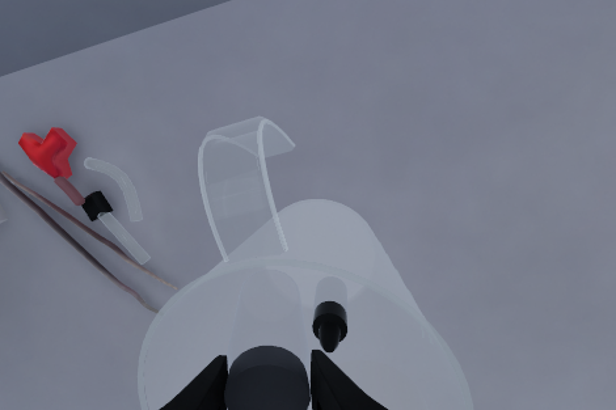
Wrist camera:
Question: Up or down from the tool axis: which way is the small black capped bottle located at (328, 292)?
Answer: down

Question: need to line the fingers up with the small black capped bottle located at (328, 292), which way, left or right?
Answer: right

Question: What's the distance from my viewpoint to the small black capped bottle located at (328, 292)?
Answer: 188 mm

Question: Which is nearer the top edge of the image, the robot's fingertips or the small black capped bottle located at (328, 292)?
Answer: the small black capped bottle located at (328, 292)

